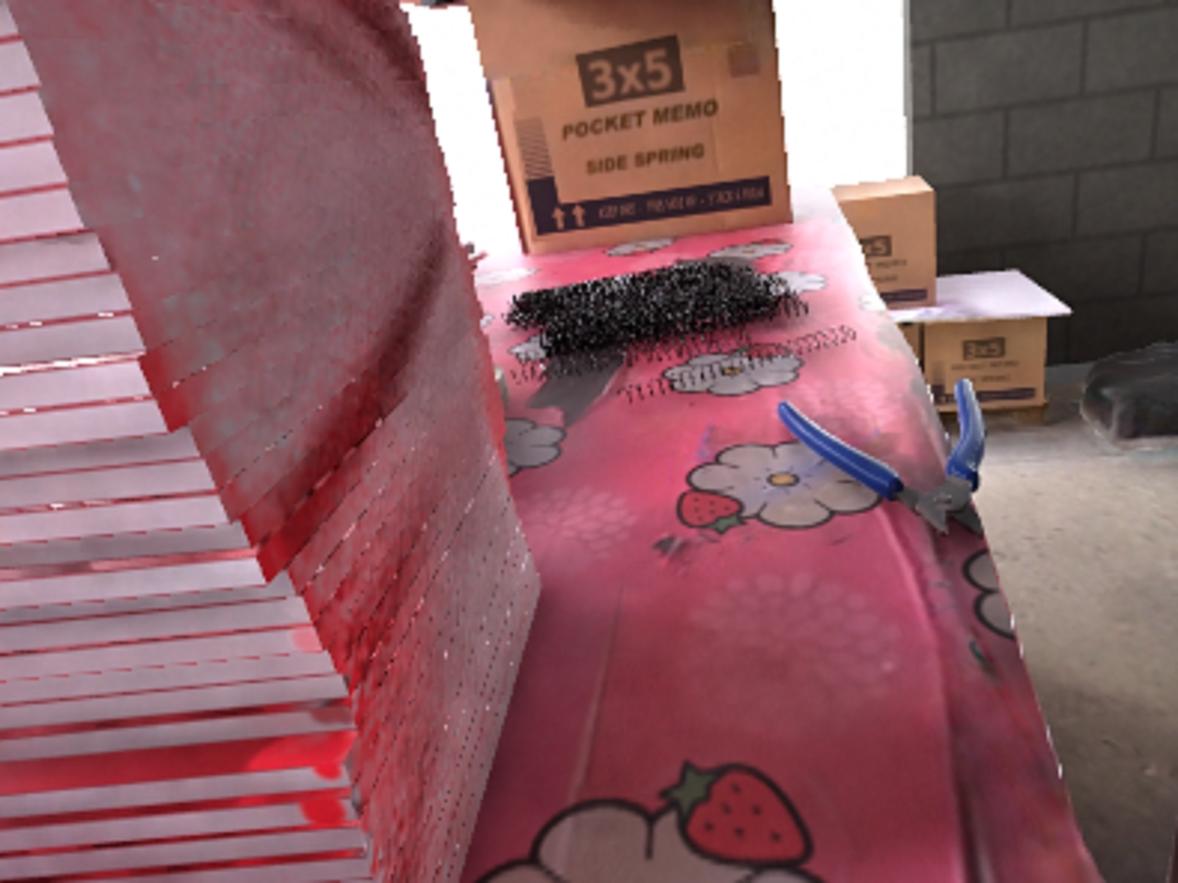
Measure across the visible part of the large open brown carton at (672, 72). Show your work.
Physical span ≈ 30.2 cm
Edges: (489, 95), (777, 59)
Span in the image = √((777 - 489)² + (95 - 59)²) = 290 px
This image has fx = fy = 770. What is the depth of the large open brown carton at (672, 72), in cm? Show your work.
Distance = focal length × physical span / span in the image = 770 × 30.2 / 290 = 80.2 cm
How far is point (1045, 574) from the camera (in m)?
1.529
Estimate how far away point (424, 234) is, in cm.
20.1
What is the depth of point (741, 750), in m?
0.193
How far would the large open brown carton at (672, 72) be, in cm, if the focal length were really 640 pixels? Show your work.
Distance = focal length × physical span / span in the image = 640 × 30.2 / 290 = 66.6 cm
